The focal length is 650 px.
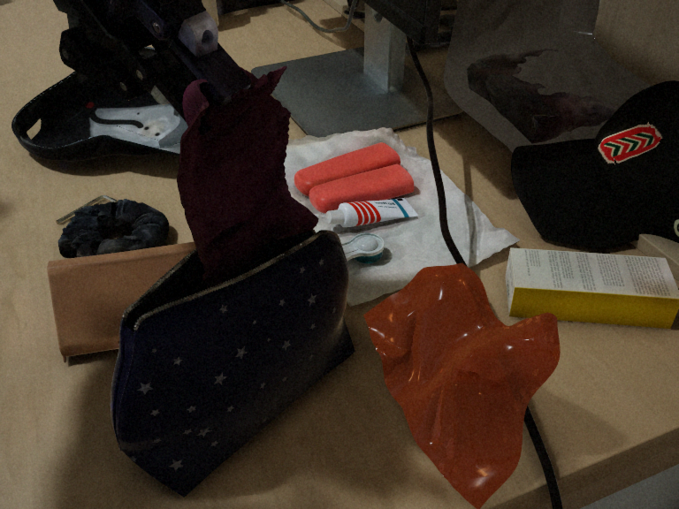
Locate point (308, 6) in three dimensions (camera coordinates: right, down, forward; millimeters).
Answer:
(-56, -440, 1145)

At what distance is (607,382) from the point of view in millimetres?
476

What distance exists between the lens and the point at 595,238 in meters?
0.593

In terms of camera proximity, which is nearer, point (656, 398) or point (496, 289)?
point (656, 398)

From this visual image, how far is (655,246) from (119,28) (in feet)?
1.569

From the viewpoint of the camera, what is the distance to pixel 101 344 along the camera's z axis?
49.1cm

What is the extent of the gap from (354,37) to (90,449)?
782mm

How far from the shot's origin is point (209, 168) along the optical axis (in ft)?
1.172

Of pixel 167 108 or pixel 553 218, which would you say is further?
pixel 167 108

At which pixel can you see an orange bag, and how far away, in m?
[424,326], 0.452 m

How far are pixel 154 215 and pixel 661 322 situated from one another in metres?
0.450

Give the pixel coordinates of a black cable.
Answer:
(444,223)

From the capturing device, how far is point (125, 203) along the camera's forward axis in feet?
2.043

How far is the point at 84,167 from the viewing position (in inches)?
28.43

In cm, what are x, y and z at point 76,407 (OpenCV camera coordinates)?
(-18.8, 11.0, 46.2)

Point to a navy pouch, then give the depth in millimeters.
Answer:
(225, 371), 385 millimeters

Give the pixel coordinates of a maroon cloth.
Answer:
[255,208]

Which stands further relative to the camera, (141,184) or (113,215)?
(141,184)

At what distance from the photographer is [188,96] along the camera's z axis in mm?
311

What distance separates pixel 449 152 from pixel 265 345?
416mm

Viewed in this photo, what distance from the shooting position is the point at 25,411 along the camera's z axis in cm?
46.0

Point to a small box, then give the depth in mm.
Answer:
(607, 288), 507 mm
